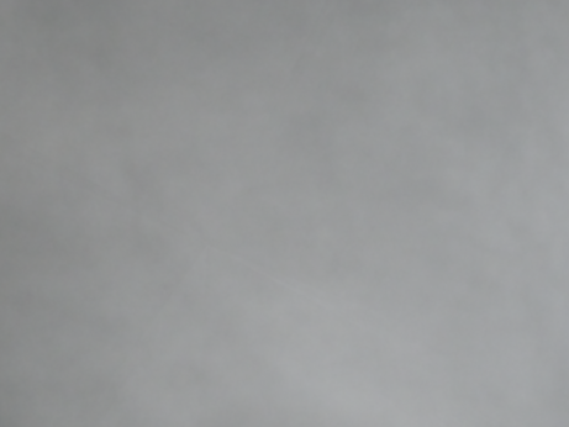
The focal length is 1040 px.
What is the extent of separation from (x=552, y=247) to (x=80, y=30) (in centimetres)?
14.0

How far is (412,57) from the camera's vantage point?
272mm

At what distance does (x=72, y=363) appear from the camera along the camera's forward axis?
0.986ft

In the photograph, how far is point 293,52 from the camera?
0.273 m

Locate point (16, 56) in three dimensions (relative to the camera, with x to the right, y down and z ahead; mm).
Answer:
(-71, -42, 276)

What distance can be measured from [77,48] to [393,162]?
3.51 inches

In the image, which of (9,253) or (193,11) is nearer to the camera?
(193,11)

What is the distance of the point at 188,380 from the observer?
0.987 ft

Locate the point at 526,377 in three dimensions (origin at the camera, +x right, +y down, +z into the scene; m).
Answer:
(0.069, 0.047, 0.297)

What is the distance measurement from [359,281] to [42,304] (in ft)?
0.295

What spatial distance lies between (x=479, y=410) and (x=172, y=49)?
13.5 centimetres

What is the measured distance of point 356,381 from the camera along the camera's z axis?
0.982 ft

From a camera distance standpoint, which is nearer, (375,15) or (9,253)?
(375,15)

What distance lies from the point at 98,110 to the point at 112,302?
0.181ft

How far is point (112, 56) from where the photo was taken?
275 mm

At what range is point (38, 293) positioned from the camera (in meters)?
0.295

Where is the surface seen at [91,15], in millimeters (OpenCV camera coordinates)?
(-50, -52, 272)

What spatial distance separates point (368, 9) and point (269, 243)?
0.227 ft

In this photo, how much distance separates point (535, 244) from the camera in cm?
28.6

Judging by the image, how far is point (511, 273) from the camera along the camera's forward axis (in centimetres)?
28.9
